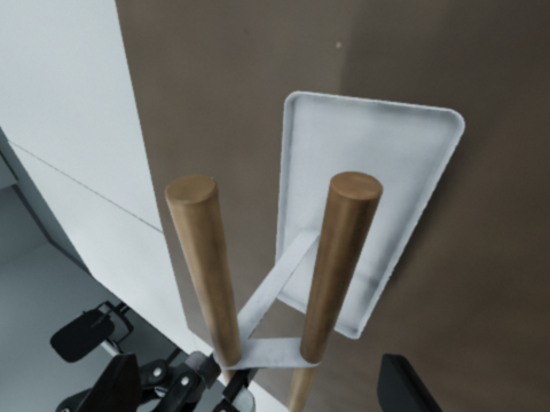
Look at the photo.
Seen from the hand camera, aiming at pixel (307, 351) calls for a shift down.
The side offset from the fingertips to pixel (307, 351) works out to 1.0 inches to the right.
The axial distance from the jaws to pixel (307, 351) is 1.1 inches.
